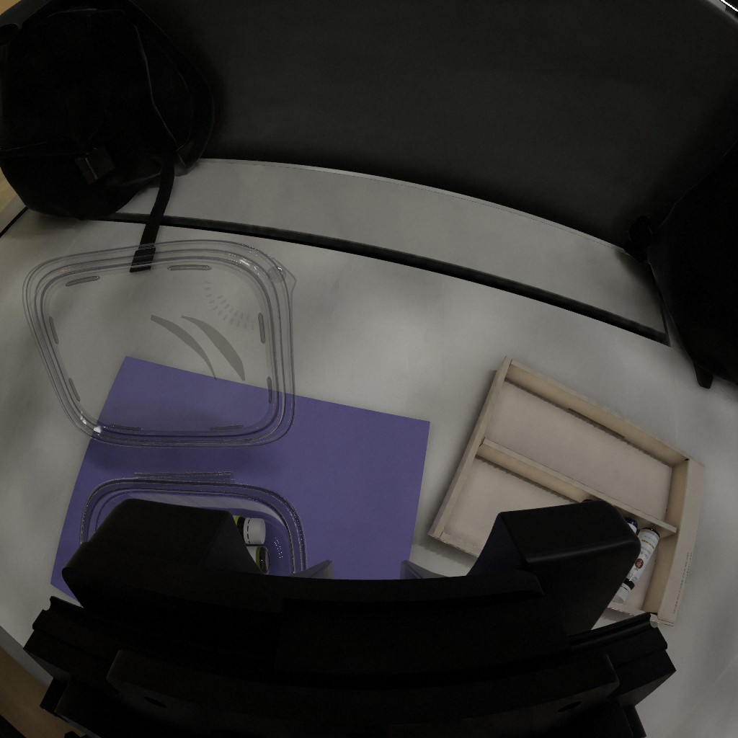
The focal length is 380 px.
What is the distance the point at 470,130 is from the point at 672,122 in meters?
0.284

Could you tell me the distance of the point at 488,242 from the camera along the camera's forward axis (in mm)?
449

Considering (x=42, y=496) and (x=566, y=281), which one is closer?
(x=42, y=496)

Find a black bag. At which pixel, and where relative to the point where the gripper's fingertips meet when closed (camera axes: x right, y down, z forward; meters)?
[98,108], offset (-0.343, -0.414, 0.166)

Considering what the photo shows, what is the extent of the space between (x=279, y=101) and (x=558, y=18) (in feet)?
1.276

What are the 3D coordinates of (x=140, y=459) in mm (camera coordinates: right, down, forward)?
(-215, 85, 302)

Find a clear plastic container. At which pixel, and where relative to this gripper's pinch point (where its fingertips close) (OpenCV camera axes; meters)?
(143, 329), offset (-0.132, -0.107, 0.052)

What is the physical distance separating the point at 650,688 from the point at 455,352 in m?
0.357

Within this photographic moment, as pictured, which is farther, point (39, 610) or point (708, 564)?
point (708, 564)

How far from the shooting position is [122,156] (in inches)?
15.36

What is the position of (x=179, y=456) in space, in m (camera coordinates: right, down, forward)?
(-0.173, 0.080, 0.307)

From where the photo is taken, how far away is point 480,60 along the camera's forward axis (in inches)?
13.13

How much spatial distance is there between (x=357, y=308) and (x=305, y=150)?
0.316 meters

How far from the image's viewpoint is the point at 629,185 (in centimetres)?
40.7

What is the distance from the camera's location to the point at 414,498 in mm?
304

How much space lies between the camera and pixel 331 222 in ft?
1.476

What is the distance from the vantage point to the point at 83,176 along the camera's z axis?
1.282ft

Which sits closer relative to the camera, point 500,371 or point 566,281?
point 500,371

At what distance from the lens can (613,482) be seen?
0.313m
